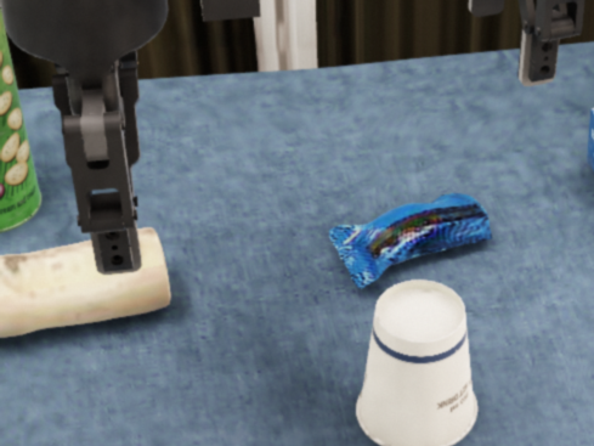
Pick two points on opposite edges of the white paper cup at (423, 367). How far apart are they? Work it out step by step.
Actual size ≈ 6.4 cm
Edge pixels: (368, 357), (471, 377)
Size in pixels = √((471 - 368)² + (377 - 357)²) = 105 px
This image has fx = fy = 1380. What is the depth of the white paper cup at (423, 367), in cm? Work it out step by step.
Distance = focal length · actual size / size in pixels = 1380 · 6.4 / 105 = 84.1 cm
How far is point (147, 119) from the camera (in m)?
1.094
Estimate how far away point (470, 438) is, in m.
0.845
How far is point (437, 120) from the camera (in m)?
1.095
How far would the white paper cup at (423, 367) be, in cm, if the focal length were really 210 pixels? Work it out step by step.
Distance = focal length · actual size / size in pixels = 210 · 6.4 / 105 = 12.8 cm
